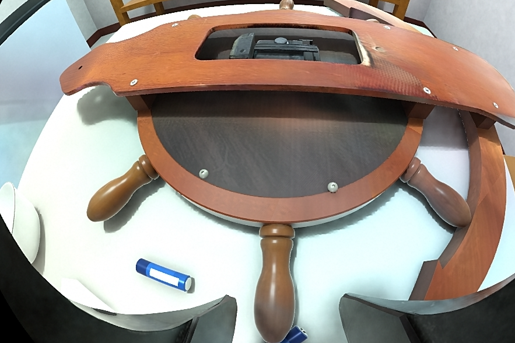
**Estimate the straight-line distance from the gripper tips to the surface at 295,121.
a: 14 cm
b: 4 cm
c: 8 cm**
a

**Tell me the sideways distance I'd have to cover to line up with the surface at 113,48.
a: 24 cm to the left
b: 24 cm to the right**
a

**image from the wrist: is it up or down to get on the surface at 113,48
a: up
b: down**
a

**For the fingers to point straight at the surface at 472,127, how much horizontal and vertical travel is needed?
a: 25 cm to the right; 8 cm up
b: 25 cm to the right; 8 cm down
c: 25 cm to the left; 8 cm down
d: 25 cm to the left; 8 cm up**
a

